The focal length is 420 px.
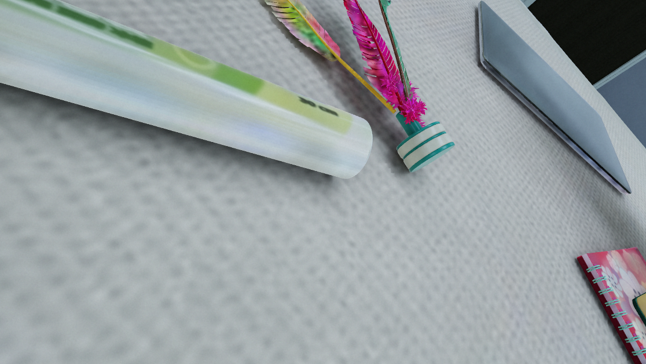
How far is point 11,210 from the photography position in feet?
0.510

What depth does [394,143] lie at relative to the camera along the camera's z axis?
1.072ft

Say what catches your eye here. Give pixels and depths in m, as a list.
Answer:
- grey laptop (507, 54): 0.586 m
- colourful feather shuttlecock (424, 150): 0.291 m
- red calendar (611, 279): 0.402 m

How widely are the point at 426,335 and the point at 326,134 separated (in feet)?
0.418

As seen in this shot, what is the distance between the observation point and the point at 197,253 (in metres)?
0.188

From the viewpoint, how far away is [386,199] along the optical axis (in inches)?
11.24

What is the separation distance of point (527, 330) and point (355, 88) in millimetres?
219

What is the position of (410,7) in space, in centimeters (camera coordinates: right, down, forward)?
(10.4, -20.7, 50.0)

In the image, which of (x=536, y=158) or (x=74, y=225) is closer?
(x=74, y=225)

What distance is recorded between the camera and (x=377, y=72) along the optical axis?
30.2 cm

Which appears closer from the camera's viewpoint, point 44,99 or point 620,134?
point 44,99

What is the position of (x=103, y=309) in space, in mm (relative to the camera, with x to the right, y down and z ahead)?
(-79, 46, 156)

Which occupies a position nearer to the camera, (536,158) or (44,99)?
(44,99)

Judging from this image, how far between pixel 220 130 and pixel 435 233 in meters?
0.171

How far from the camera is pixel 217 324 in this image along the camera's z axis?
0.580ft

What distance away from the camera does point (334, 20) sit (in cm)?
37.3

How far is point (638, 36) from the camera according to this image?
151.0cm

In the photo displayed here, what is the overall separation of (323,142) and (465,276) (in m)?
0.147
